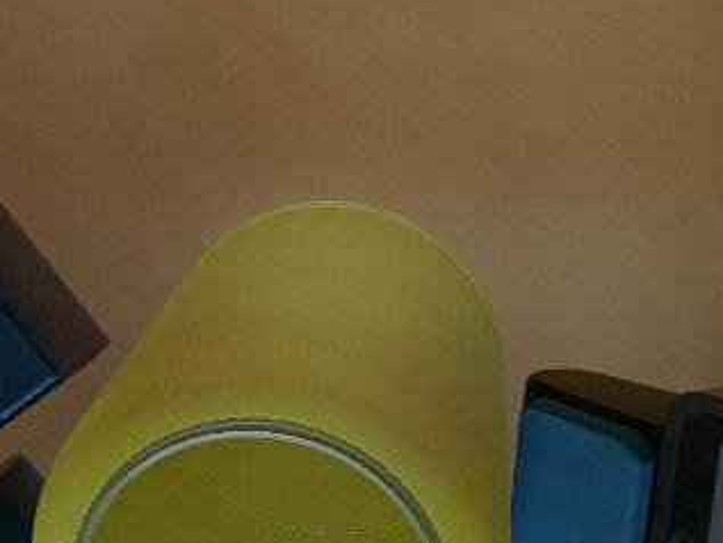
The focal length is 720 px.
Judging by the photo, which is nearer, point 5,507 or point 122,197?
point 5,507

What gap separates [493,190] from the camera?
0.23 m

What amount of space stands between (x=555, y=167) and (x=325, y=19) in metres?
0.08

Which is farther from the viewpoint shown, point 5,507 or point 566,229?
point 566,229

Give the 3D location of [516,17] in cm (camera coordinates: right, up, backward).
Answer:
(4.6, 7.5, -21.4)

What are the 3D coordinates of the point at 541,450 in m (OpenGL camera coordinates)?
(0.023, -0.023, -0.092)

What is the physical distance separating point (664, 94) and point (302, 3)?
0.11 m

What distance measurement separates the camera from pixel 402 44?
0.22 meters

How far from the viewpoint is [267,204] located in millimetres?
229

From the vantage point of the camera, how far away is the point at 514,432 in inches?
9.49

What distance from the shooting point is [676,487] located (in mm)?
80

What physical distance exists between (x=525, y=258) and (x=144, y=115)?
12.8cm

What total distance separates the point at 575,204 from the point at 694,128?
40 millimetres

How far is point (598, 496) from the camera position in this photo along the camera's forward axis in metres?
0.09

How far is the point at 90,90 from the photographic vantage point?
0.22 metres

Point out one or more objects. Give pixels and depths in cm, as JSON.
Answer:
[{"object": "yellow plastic cup", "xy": [297, 466], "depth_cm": 7.7}]

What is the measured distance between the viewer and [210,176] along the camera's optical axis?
22.8cm
